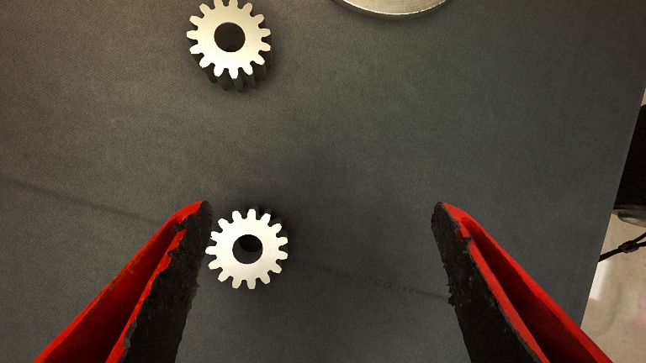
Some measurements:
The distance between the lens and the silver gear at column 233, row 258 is 0.15 metres.
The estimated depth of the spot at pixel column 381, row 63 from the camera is 0.19 metres.
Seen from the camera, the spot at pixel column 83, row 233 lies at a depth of 0.17 metres.
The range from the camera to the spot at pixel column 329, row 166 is 0.19 metres.
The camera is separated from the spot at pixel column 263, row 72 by 0.17 metres.
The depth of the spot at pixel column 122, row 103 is 0.17 metres.
